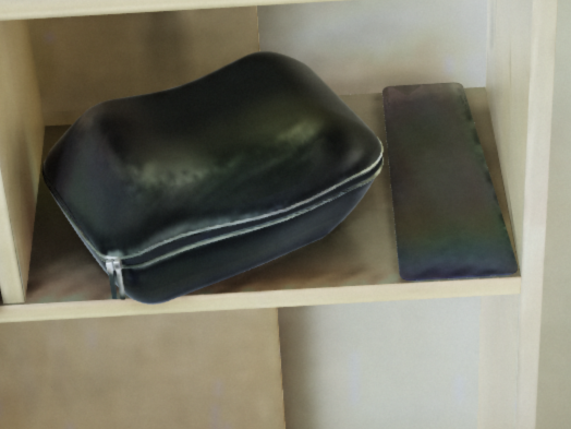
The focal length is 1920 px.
Q: From this vantage point, how far off is point (324,116) in feet? Use a full sentence.
A: The camera sees point (324,116) at a depth of 4.7 ft.
Q: Roughly how far is point (76,188) from the black zippered case at (217,176) in the actual scene in feet? Use a full sentence.
A: The Euclidean distance from point (76,188) to the black zippered case at (217,176) measures 0.4 ft.
Q: Where along the depth axis is the black zippered case at (217,176), counting from the camera in feet? Use a full sentence.
A: The black zippered case at (217,176) sits 4.6 ft from the camera.
Q: Compute the depth of point (76,188) in camera coordinates. I need it in feet. Use a full sentence.
A: Looking through the camera, point (76,188) is about 4.7 ft away.
